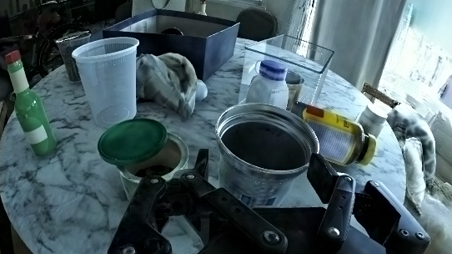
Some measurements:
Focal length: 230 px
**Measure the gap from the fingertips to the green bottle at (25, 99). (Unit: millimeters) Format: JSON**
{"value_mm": 331}

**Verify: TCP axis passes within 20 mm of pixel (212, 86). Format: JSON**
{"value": false}

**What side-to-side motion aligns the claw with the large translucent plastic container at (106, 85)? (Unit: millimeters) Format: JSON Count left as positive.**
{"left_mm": 206}

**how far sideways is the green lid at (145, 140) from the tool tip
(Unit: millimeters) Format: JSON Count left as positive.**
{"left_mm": 115}

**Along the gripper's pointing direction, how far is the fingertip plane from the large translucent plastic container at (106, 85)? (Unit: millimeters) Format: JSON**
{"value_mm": 167}

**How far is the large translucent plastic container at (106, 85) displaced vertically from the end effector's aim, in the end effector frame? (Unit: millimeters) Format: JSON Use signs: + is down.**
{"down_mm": -41}

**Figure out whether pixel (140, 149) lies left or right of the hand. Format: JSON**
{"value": "left"}

